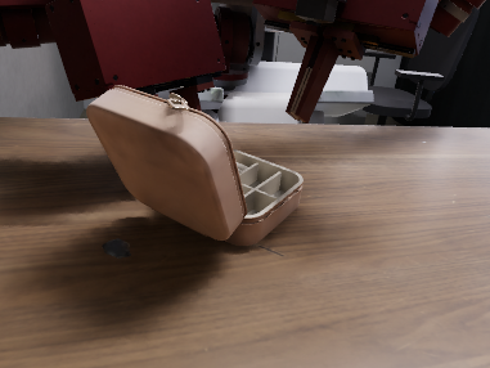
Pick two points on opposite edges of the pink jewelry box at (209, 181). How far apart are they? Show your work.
Real size ≈ 16.3 cm
Edges: (90, 103), (277, 225)
Apparent size = √((277 − 90)² + (225 − 103)²) = 223 px
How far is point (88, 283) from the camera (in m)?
0.247
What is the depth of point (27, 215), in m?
0.301
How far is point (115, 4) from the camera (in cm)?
29.7
